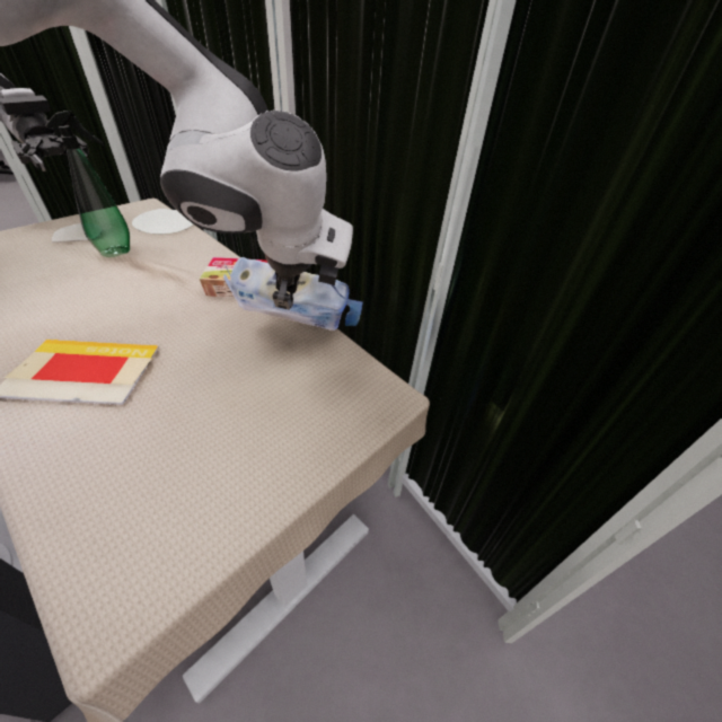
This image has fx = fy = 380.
What's the depth to the flat white slab at column 163, row 218 in cm? -> 116.0 centimeters.
How far is the clear green spray bottle at column 102, row 205 from where the picture was taken in cm? -> 89.8 centimeters.
From the camera's point of view, which is nearer: pixel column 20, row 450 or pixel column 157, row 602? -> Pixel column 157, row 602.
At what distance from the camera does the booklet at column 121, row 395 appear in cm? -> 63.7 centimeters.
Of pixel column 79, row 352 and pixel column 11, row 280, which is a longer way from the camera? -> Pixel column 11, row 280.
